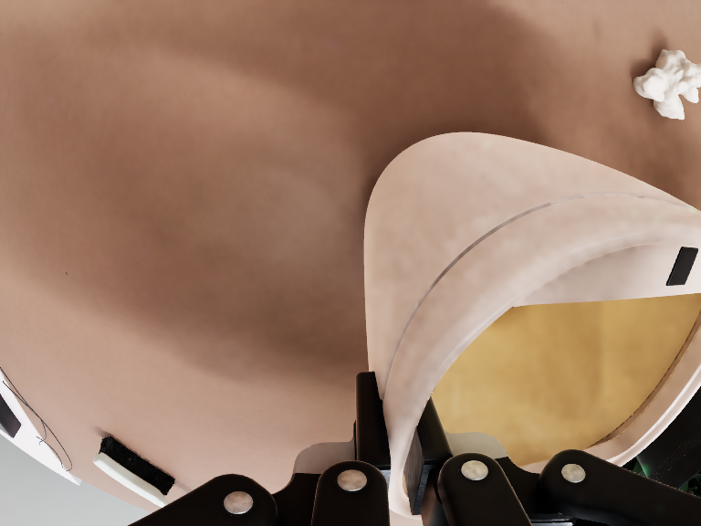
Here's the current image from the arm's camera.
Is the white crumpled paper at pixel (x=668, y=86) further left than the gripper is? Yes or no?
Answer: no
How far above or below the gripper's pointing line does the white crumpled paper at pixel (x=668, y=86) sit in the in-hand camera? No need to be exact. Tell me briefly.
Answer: 15 cm up in the tool frame.
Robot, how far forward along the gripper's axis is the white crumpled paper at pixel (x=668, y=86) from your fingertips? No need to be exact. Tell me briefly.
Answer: 7 cm more.
